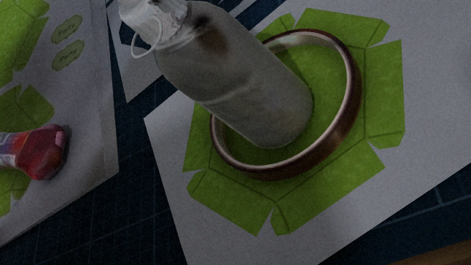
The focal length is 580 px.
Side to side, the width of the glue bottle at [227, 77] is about 41 millimetres.
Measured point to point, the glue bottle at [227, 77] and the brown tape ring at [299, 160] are 56 millimetres apart.
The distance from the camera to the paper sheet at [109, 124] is 403 millimetres.
